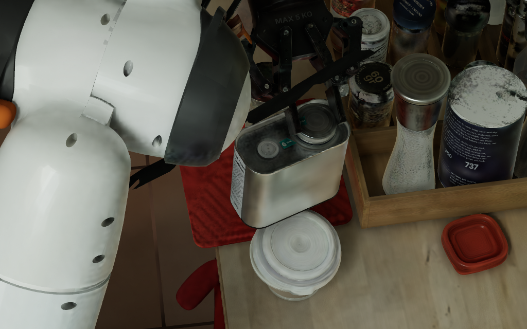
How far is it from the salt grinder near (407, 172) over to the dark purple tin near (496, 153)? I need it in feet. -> 0.3
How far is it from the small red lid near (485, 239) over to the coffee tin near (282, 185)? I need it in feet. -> 0.9
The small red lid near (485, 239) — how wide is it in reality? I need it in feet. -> 0.2
